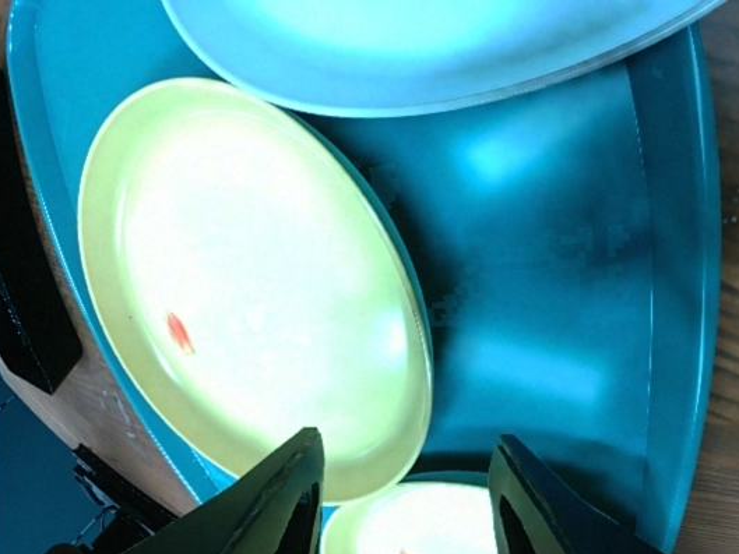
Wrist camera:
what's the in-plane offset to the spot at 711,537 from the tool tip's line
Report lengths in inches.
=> right: 5.2in, then down: 3.2in
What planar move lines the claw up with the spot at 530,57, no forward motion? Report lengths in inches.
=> right: 1.1in, then up: 3.4in
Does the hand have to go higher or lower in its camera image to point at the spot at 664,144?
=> up
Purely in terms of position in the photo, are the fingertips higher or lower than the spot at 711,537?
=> higher
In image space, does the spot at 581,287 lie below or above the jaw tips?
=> above
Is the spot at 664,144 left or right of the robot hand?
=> right
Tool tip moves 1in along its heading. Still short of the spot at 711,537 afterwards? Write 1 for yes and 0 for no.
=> 0
